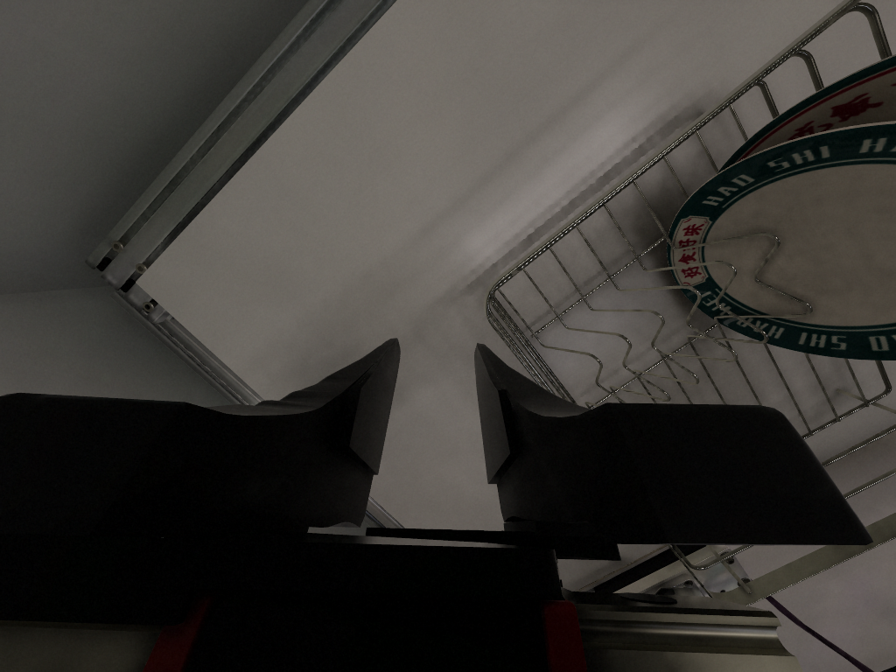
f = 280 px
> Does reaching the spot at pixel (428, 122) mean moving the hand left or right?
left
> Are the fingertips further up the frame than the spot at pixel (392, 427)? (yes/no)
yes
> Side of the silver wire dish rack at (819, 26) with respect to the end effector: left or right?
right
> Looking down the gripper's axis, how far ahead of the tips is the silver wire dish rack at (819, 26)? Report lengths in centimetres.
14.5
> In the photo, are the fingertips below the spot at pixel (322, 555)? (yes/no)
no
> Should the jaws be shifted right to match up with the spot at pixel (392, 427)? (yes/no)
no
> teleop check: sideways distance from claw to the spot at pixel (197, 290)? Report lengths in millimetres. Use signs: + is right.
-270
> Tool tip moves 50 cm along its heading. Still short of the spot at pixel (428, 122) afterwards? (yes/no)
no
